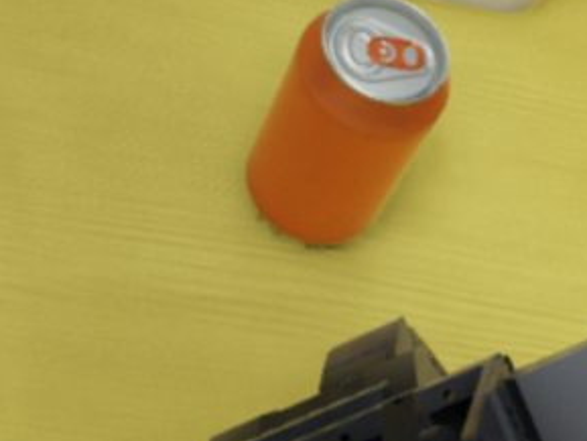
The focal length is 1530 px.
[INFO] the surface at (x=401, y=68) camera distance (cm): 62
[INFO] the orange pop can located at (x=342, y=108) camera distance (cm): 61
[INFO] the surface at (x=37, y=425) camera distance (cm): 62
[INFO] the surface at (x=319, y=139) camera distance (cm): 63
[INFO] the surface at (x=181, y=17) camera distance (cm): 75
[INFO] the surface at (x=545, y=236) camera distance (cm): 74
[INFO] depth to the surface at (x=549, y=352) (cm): 71
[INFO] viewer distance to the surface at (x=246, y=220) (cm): 70
